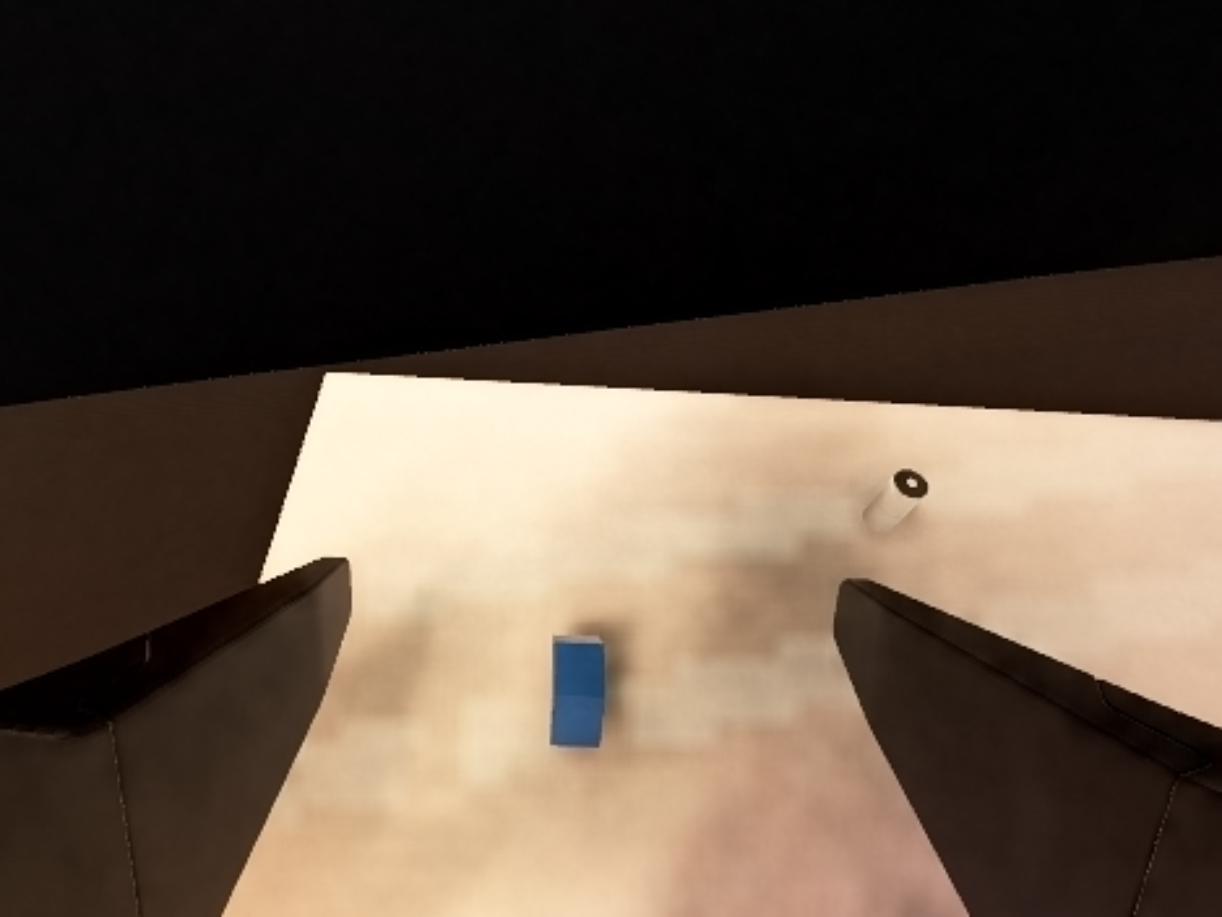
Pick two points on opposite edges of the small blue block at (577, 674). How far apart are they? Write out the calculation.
Physical size: about 2.2 cm
Edges: (577, 635), (577, 747)
Apparent size = 747 - 635 = 112 px
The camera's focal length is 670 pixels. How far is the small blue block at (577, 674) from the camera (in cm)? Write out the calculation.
Depth = focal length * physical size / apparent size = 670 * 2.2 / 112 = 13.2 cm
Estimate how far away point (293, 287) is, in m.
0.637
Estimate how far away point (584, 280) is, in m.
0.696
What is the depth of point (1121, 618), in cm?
15.6
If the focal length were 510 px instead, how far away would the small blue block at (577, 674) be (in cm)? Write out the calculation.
Depth = focal length * physical size / apparent size = 510 * 2.2 / 112 = 10.0 cm
